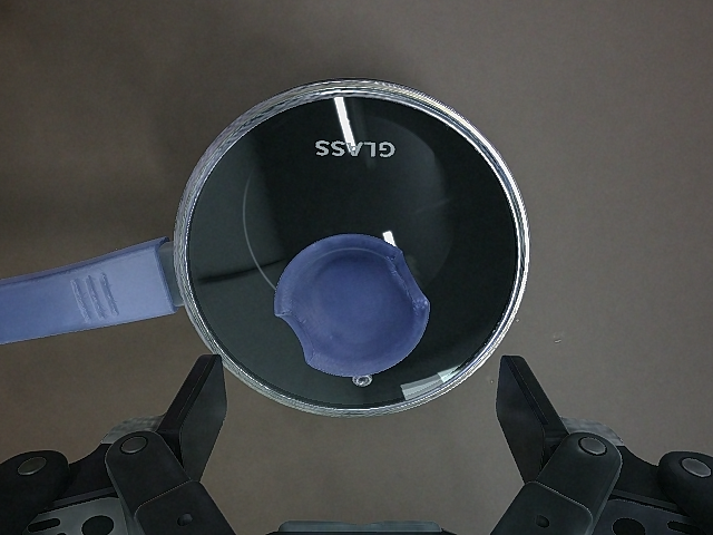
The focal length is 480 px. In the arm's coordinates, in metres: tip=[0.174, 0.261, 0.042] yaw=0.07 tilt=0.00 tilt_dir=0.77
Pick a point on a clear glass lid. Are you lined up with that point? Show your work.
Clear glass lid: at (348, 231)
Spot straight below the gripper: (359, 306)
Offset right in the image ~ -0.005 m
Offset up in the image ~ 0.028 m
Image right, in the arm's axes = (cos(yaw), sin(yaw)) = (cos(0.07), sin(0.07)) = (0.998, 0.070)
Image up, in the arm's axes = (-sin(yaw), cos(yaw)) = (-0.070, 0.998)
Move = offset right * image right + offset up * image up = -0.005 * (0.998, 0.070) + 0.028 * (-0.070, 0.998) = (-0.007, 0.028) m
Goal = tip + move = (0.174, 0.261) + (-0.007, 0.028) = (0.167, 0.289) m
Length of the move = sqrt((-0.007)**2 + 0.028**2) = 0.029 m
Lined up (within 0.02 m)? 0.029 >= 0.02, so no
